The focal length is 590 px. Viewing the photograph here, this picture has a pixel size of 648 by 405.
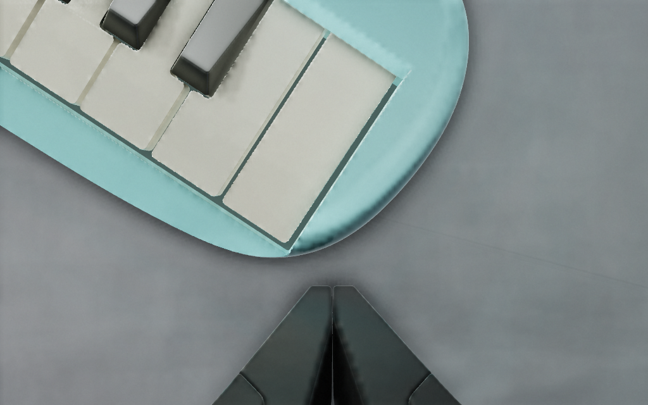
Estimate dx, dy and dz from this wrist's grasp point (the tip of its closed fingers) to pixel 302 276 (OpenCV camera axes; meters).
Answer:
(-0.006, -0.005, 0.011)

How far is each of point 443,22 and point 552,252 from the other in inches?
2.25

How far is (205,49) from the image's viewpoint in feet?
0.326

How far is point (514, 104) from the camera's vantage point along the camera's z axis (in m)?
0.125

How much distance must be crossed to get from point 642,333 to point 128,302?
11.1 cm

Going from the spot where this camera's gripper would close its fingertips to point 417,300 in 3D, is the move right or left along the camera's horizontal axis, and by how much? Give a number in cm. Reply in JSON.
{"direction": "right", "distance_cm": 1.9}

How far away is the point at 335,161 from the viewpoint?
103 millimetres

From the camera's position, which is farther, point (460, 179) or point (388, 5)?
point (460, 179)

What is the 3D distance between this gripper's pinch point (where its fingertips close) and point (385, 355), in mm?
32

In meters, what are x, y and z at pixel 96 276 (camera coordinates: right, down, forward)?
(-0.049, 0.016, 0.127)

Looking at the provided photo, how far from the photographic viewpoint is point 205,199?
0.353 feet

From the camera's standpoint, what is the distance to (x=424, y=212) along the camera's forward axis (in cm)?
12.6

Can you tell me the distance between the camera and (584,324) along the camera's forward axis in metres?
0.127

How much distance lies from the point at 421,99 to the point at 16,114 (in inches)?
2.84

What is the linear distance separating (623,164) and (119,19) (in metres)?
0.104

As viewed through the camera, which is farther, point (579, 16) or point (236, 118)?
point (579, 16)

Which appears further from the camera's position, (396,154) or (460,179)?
(460,179)

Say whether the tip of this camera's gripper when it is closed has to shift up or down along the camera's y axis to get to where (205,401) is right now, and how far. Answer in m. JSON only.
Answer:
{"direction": "down", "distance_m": 0.022}

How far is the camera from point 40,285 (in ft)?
0.416

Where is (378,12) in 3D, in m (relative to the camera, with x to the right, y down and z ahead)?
(0.009, -0.032, 0.099)

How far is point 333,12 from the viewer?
99 millimetres

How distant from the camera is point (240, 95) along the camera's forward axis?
103mm

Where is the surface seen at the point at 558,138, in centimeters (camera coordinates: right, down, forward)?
(5.0, -1.4, 12.5)

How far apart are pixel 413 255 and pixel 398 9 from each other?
0.052 metres

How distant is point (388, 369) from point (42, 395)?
0.086 m
